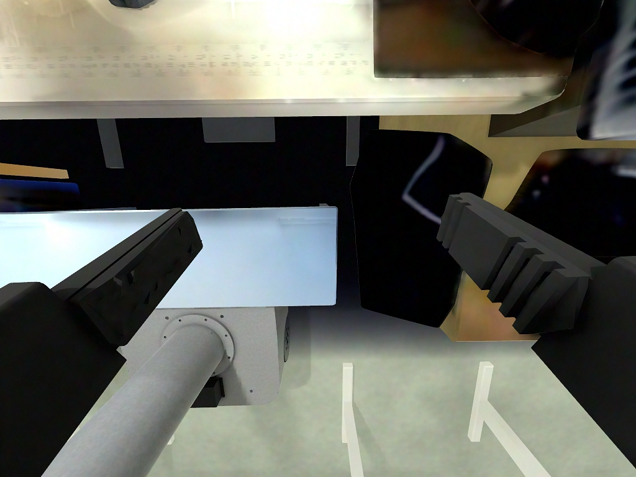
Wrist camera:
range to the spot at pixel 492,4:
174 mm.
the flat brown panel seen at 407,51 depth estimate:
189 mm.
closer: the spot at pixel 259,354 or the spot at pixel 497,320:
The spot at pixel 497,320.
